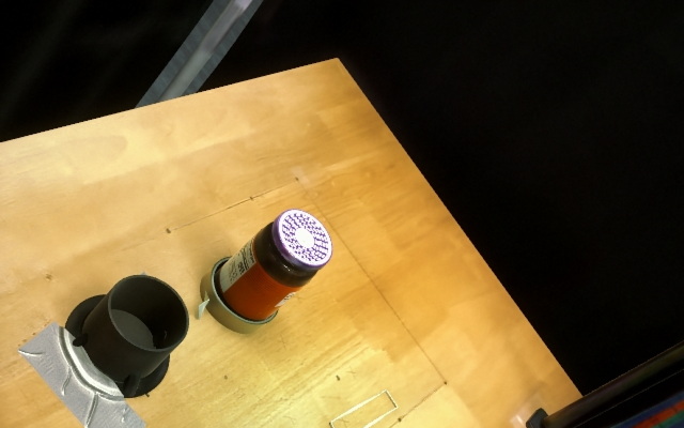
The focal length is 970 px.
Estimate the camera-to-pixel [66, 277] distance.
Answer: around 91.6 centimetres
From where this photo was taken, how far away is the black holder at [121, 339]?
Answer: around 84.0 centimetres
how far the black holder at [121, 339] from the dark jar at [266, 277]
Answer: around 16.4 centimetres
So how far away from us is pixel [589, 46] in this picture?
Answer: around 125.6 centimetres
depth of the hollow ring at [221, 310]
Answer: around 98.4 centimetres
